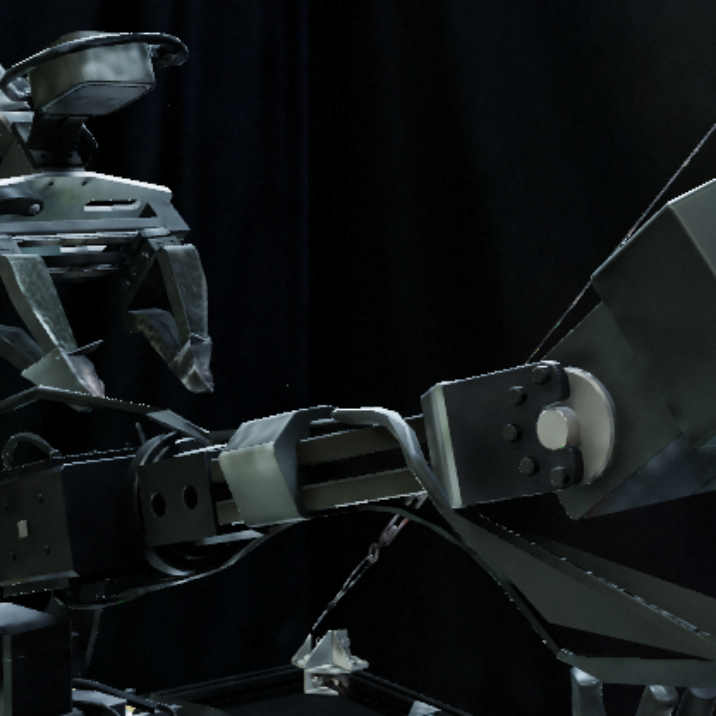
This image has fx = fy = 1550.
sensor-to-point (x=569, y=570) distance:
0.349m.
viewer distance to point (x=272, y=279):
1.291m.
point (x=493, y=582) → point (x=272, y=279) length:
0.316m.
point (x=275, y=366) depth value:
1.300m.
